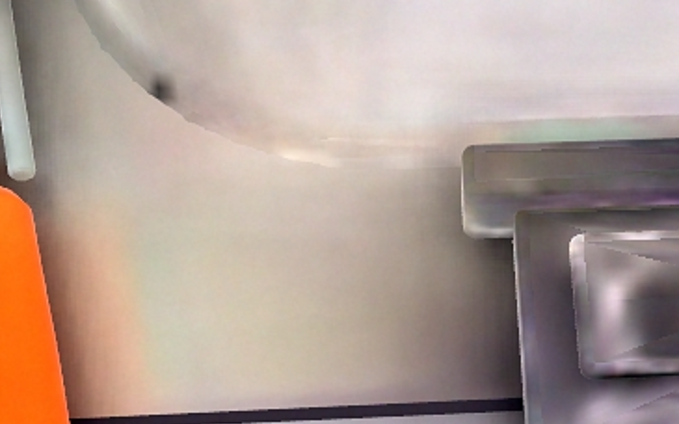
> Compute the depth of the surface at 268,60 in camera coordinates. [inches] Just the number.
6.1
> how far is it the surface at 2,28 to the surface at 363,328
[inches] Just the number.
2.4
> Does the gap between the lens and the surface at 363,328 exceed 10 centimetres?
yes
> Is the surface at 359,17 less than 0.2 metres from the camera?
yes
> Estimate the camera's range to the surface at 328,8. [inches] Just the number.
5.6
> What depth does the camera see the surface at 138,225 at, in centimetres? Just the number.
16.7
